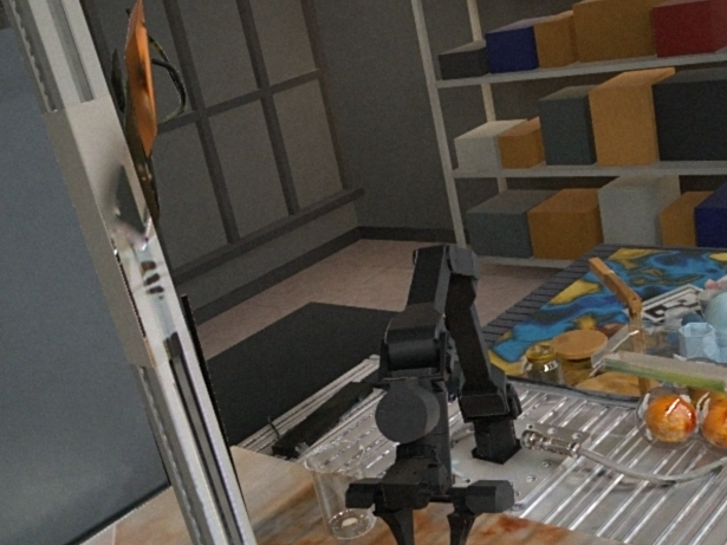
the point at (242,445) or the point at (142,99) farther away ... the point at (242,445)
the long black bar located at (339,409) depth estimate ... 1.80 m
deeper object, the point at (706,506) vs the point at (722,273) ... the point at (722,273)
the point at (142,99) to the point at (722,273) straight line ... 2.05 m
camera-to-point at (72,410) distance ... 1.56 m
the point at (655,479) vs the point at (88,225) farther ... the point at (655,479)
line length the long black bar located at (339,409) to the point at (72,410) ... 0.50 m
